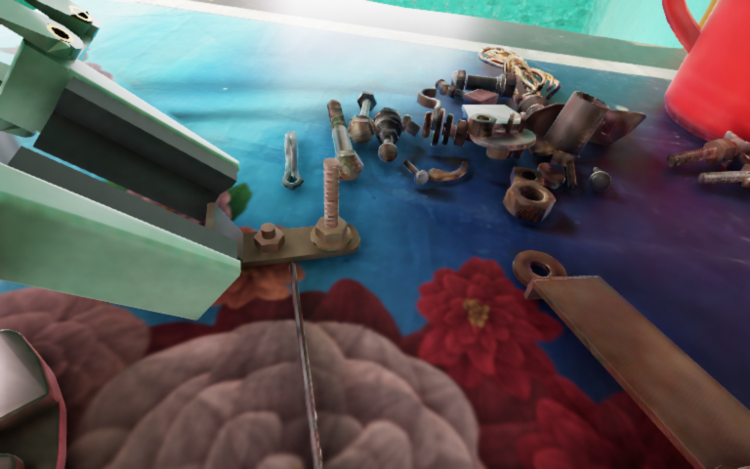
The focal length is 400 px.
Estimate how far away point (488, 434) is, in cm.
9.8
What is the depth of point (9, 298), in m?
0.115
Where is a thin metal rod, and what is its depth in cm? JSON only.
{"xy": [317, 454], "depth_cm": 8.9}
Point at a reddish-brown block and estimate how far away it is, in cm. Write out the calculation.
Position in the image: (474, 100)
Opposite edges: (447, 92), (496, 100)
Size in the image = sqrt((496 - 447)^2 + (100 - 92)^2) = 50 px
Actual size: about 3.0 cm
Depth = focal length * actual size / size in the image = 400 * 3.0 / 50 = 24.0 cm
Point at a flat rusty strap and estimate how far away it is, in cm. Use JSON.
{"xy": [655, 359], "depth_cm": 10.0}
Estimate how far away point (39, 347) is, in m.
0.105
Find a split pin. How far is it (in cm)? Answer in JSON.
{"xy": [292, 153], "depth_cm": 18.0}
